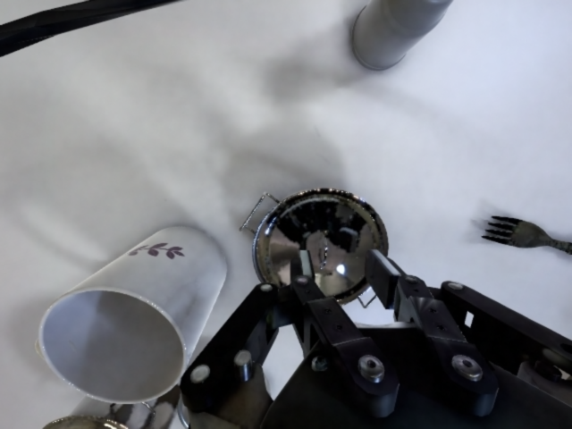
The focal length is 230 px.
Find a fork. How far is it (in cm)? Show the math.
Position in the image: (532, 239)
Endpoints: (525, 248), (531, 222)
Size in pixels = √((531 - 525)² + (248 - 222)²) = 27 px
True size ≈ 2.5 cm
Distance from the camera = focal length × true size / size in pixels = 230 × 2.5 / 27 = 21.3 cm
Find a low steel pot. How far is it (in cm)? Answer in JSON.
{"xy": [259, 274], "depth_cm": 18.4}
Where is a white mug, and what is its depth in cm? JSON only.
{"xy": [93, 339], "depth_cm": 15.9}
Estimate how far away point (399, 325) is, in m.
0.09
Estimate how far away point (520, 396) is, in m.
0.06
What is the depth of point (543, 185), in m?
0.21
